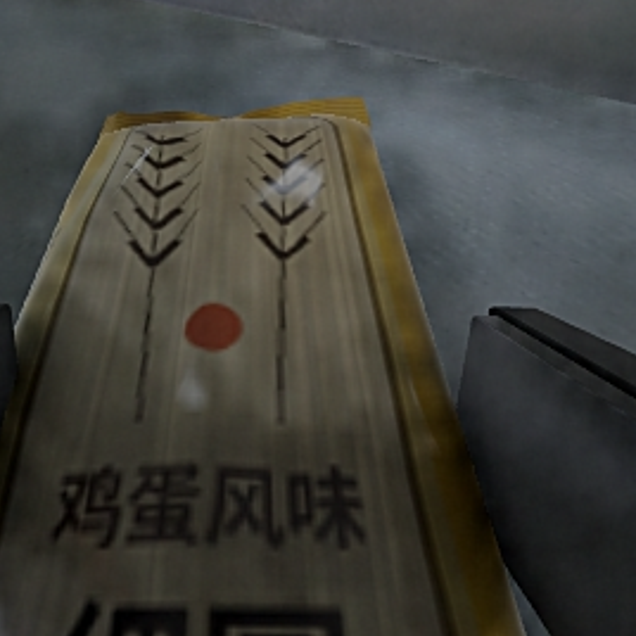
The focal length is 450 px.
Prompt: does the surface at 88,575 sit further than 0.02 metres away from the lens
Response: yes

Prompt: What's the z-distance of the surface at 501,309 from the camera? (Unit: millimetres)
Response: I'd say 69 millimetres.

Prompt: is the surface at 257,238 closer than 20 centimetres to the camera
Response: yes

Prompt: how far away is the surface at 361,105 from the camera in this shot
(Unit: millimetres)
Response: I'd say 142 millimetres.

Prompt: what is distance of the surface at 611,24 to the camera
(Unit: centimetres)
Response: Roughly 23.6 centimetres.

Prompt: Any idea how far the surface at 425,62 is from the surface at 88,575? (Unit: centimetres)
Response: Around 29.3 centimetres.

